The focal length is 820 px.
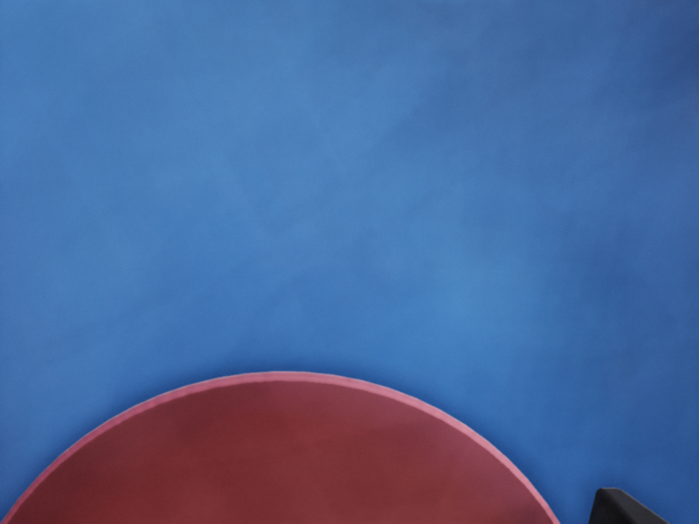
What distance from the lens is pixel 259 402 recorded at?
0.352 feet

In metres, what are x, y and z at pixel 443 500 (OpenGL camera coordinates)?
(0.013, -0.032, -0.110)

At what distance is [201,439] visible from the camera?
0.11 m

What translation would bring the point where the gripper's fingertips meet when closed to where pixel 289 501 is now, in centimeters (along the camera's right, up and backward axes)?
(0.1, 0.4, 0.2)

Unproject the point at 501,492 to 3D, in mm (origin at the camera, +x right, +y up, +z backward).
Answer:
(20, -31, -110)

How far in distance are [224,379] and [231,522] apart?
0.02 metres

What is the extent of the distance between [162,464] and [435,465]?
1.42 inches

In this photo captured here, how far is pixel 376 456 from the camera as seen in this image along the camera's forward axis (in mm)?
109

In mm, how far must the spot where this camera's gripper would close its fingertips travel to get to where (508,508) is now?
31

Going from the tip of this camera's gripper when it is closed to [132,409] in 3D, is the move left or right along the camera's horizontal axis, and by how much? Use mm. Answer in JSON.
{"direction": "left", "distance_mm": 20}

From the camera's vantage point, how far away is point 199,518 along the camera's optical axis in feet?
0.35

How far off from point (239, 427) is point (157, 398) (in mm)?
11

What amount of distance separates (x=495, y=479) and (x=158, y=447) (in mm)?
45

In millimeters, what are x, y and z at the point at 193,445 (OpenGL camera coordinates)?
(-21, -24, -107)

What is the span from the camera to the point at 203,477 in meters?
0.11

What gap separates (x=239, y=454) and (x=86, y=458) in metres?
0.02

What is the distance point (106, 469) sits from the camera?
0.11 metres

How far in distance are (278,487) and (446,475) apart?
0.074ft

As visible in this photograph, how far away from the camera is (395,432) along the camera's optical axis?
0.356 ft

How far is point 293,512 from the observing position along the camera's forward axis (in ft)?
0.36

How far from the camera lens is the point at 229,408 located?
10.7 centimetres
